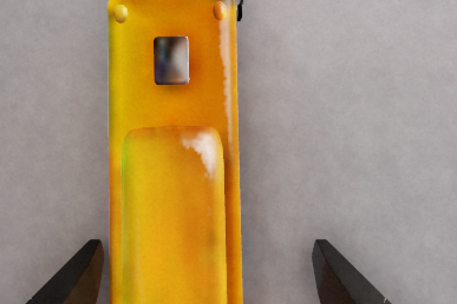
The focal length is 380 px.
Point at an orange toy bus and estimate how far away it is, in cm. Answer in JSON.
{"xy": [170, 110], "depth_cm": 12.1}
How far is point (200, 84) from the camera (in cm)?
12.2
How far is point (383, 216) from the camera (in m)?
0.176
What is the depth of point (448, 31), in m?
0.181
